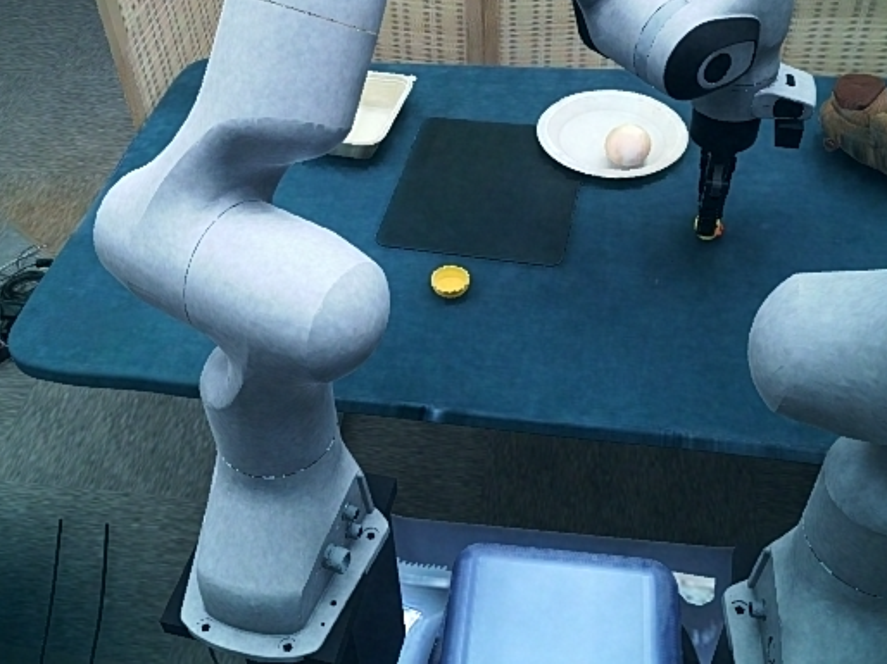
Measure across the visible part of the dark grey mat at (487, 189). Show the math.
True span ≈ 24.5 cm
Opposite edges: (398, 178), (576, 200)
Span in pixels = √((576 − 398)² + (200 − 178)²) = 179 px
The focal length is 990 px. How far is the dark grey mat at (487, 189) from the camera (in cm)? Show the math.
Distance from the camera = focal length × true span ÷ span in pixels = 990 × 24.5 ÷ 179 = 135.5 cm
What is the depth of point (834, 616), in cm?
75.3
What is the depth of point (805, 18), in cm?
169.5
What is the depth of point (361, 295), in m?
0.673
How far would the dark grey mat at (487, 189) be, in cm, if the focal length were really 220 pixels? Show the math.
Distance from the camera = focal length × true span ÷ span in pixels = 220 × 24.5 ÷ 179 = 30.1 cm
